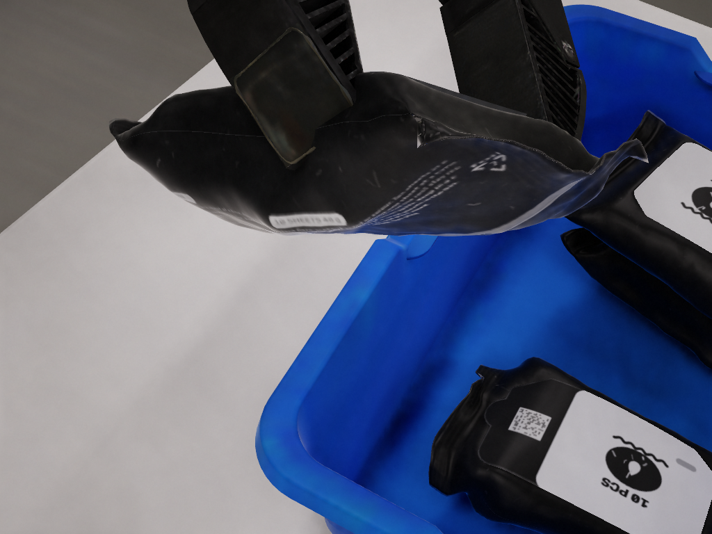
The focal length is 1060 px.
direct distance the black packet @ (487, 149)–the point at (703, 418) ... 11.9 inches
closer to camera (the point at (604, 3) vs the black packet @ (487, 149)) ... the black packet @ (487, 149)
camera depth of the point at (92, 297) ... 19.7 inches
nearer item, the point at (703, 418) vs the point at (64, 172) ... the point at (703, 418)
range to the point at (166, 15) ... 73.6 inches
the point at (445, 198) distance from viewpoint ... 9.2 inches
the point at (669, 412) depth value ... 18.7 inches
